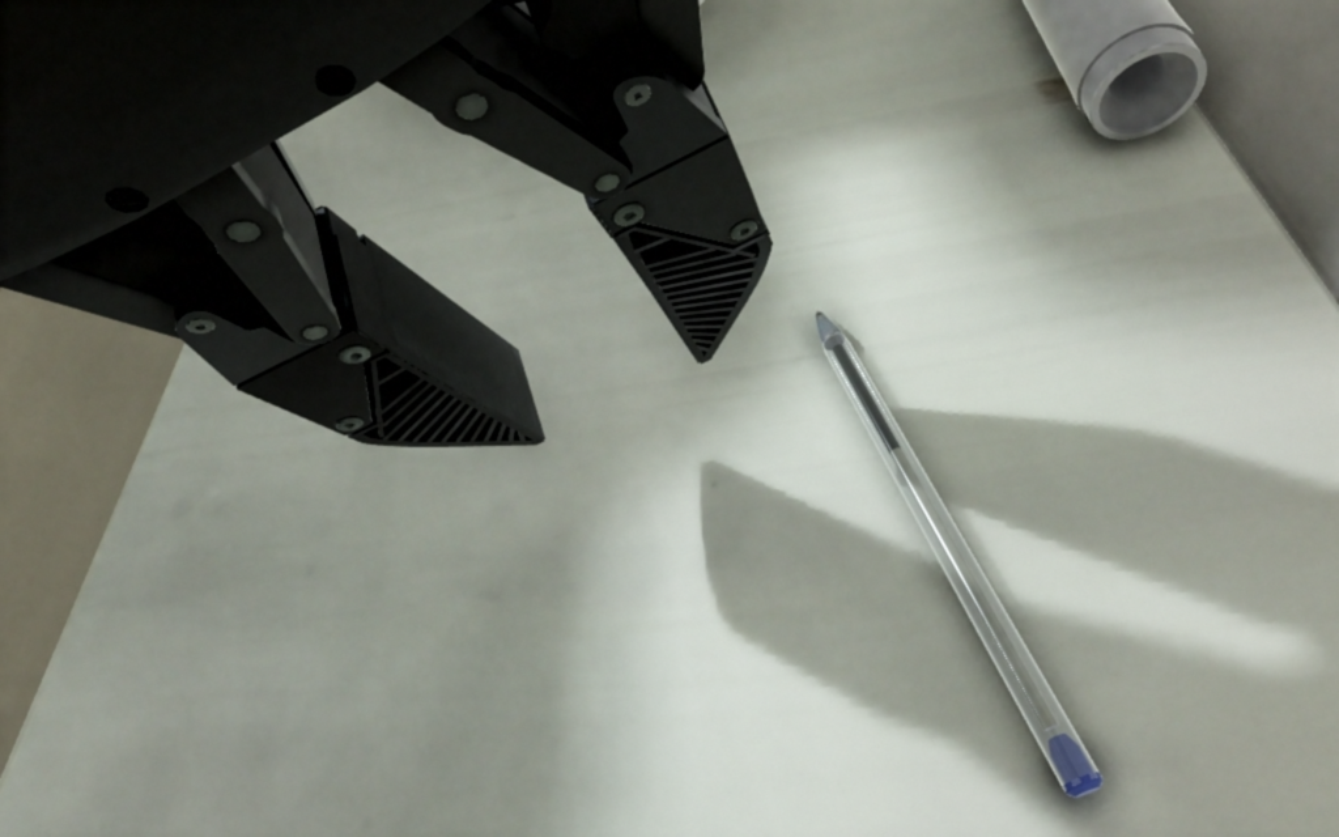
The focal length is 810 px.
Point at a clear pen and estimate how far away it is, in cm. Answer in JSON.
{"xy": [1025, 678], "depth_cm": 17.1}
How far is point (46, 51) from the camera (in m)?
0.064
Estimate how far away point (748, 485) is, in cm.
22.1
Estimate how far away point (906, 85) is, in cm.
30.7
